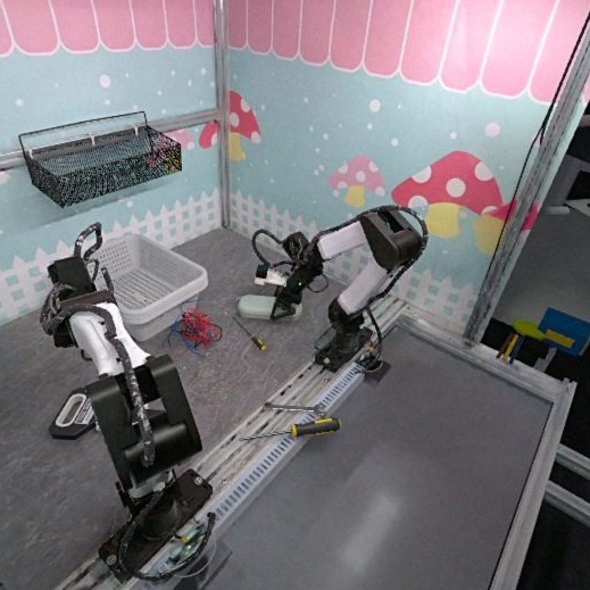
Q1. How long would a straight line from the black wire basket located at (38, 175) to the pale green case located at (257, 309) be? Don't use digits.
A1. twenty-five inches

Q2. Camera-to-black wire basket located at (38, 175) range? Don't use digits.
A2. forty inches

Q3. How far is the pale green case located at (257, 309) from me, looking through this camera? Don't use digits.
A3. forty-seven inches

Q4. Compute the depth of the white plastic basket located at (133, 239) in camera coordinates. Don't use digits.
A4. fifty-one inches

